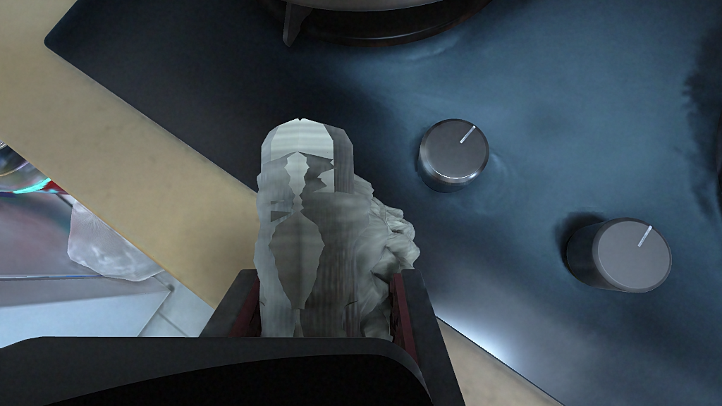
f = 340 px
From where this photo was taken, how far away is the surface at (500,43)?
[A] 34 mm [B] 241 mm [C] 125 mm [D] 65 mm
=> [B]
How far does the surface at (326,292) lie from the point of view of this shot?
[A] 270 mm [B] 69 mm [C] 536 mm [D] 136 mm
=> [B]
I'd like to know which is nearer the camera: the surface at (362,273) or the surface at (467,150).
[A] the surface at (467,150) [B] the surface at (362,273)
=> [B]
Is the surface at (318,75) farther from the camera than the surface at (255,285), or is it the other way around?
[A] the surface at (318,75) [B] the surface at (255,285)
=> [A]
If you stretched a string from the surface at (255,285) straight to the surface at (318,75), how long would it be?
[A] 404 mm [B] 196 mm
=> [B]
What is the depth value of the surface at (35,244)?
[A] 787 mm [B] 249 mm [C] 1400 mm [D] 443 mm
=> [A]
